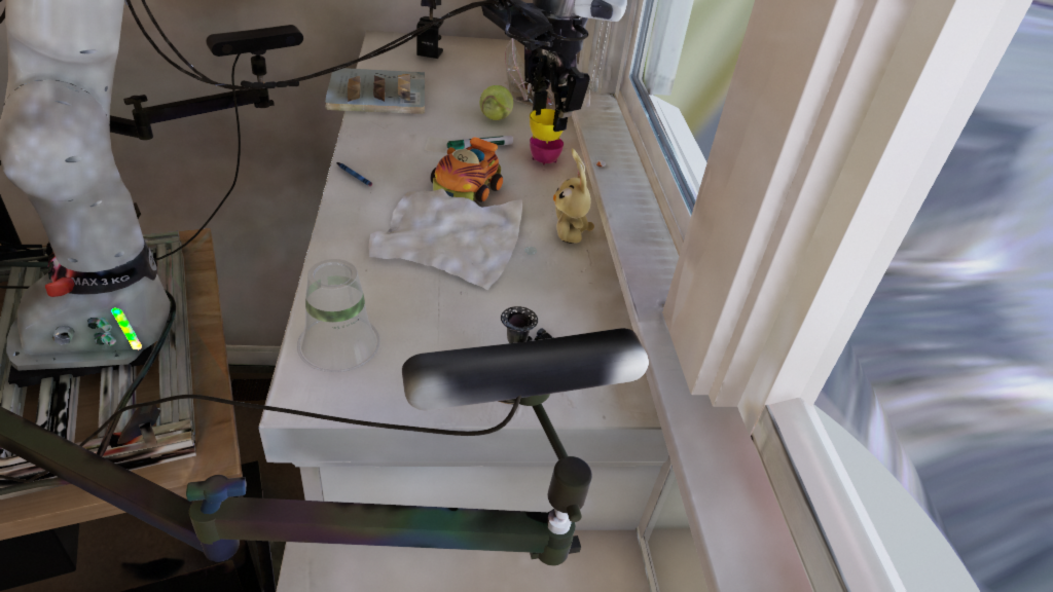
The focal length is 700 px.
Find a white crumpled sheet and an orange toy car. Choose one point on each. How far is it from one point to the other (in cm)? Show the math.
White crumpled sheet: at (426, 221), depth ~ 102.9 cm
Orange toy car: at (474, 161), depth ~ 107.8 cm
Difference across the image ~ 11.8 cm
Depth difference = 107.8 - 102.9 = 4.9 cm
Straight-line distance = sqrt(difference across the image**2 + depth difference**2) = sqrt(11.8**2 + 4.9**2) = 12.8 cm
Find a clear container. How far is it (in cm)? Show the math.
Pixel: (343, 321)
Edge pixels: (334, 371), (350, 263)
Apparent span = sqrt((350 - 334)**2 + (371 - 263)**2) = 109 px
Real span ~ 12.9 cm
Depth = focal length * real span / apparent span = 700 * 12.9 / 109 = 82.8 cm
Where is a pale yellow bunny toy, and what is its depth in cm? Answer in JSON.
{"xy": [569, 221], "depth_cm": 101.8}
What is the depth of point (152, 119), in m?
1.259
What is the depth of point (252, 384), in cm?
215.7
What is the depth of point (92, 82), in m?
0.863
